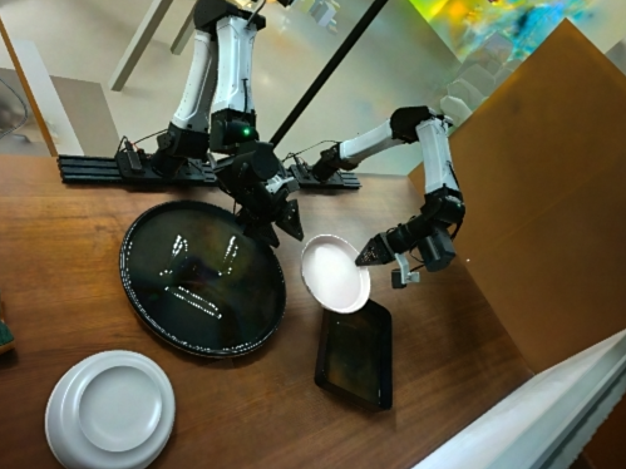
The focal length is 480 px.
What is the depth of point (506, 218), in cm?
163.1
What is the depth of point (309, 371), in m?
1.007
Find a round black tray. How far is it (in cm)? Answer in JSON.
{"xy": [185, 262], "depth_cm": 98.1}
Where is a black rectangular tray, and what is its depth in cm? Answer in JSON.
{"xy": [354, 339], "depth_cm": 113.5}
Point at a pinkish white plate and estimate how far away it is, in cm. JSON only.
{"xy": [329, 279], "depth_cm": 107.4}
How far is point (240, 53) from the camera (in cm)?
89.0
